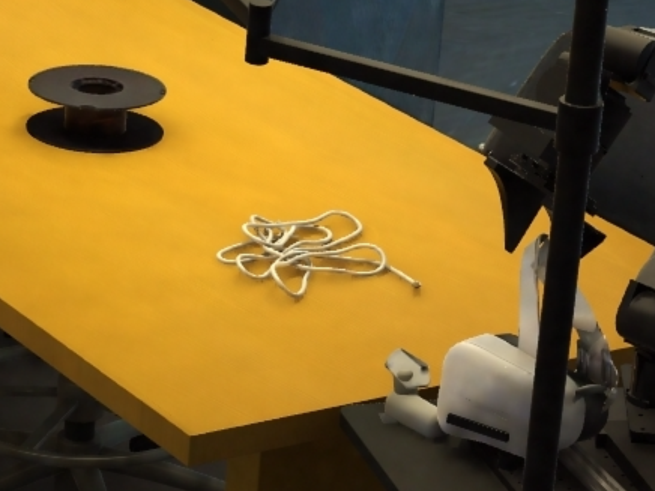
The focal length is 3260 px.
(1) Using depth, how far is the spot at (167,416) from the handheld controller at (403,364) in feet? Round it. Leave out the unit.
Solution: 1
(2) Which of the black filament spool at (99,123) or the handheld controller at (403,364) is the shorter distance from the camera?
Solution: handheld controller
(3) Can you tell if the spot at (14,147) is closer to the camera than the stool at (80,457)? True or false?
Solution: True.
(4) Between the white rope at (323,254) and the spot at (589,69), which is at greater depth?
Solution: white rope at (323,254)
(5) In this picture, how far from the camera is the spot at (126,302) in feet? Round it. Leave out the unit.
Solution: 14
(6) how far away is the spot at (619,119) from the camera in this shot
[feet] Round it. Leave out the unit.
Solution: 12
(7) Assess if the spot at (45,35) is at a larger distance from the camera than the spot at (3,320). True or false?
Solution: True.
(8) Where along the depth axis is the spot at (167,416), counting from the camera in feet? Round it. Leave out the unit.
Solution: 13
